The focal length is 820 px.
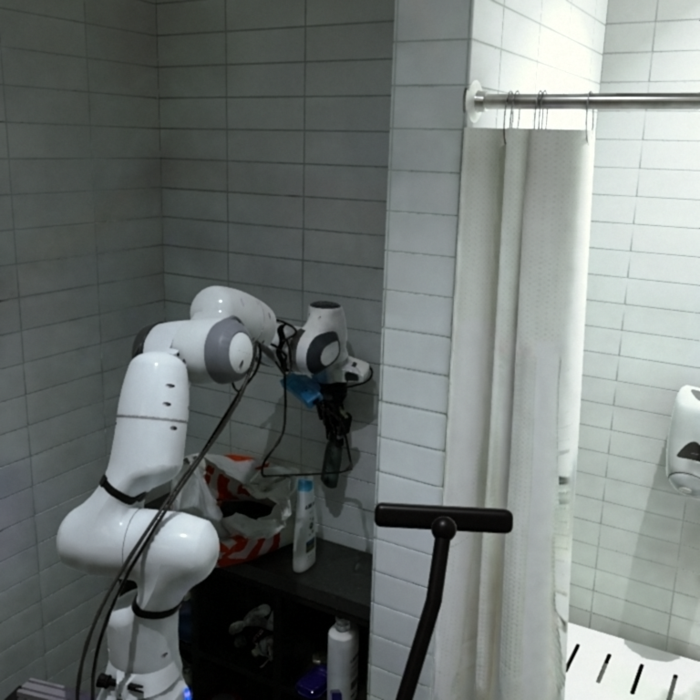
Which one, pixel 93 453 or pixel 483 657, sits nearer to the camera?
pixel 483 657

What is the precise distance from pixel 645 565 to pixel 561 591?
100.1cm

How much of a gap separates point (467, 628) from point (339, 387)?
1.873ft

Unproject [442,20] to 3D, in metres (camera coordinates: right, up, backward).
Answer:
(0.158, 0.562, -1.392)

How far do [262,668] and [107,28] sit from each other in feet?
5.162

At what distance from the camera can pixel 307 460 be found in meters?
2.042

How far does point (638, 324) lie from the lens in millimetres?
2269

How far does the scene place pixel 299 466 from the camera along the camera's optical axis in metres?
2.059

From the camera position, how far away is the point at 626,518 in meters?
2.394

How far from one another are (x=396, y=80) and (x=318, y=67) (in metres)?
0.408

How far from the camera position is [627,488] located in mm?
2376

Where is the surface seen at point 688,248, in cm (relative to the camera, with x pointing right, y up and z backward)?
(89.8, 26.9, -216.2)

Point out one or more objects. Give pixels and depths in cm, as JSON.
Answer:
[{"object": "white shampoo bottle", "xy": [303, 498], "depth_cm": 186.2}, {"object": "shower curtain", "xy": [510, 636], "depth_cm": 151.3}, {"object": "purple rounded block", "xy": [316, 685], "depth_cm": 192.4}]

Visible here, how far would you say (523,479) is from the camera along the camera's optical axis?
4.773ft

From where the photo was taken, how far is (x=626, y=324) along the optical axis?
2.286 meters

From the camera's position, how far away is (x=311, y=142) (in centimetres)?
185.4

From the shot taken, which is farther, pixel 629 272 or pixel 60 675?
pixel 629 272

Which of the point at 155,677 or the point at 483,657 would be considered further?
the point at 483,657
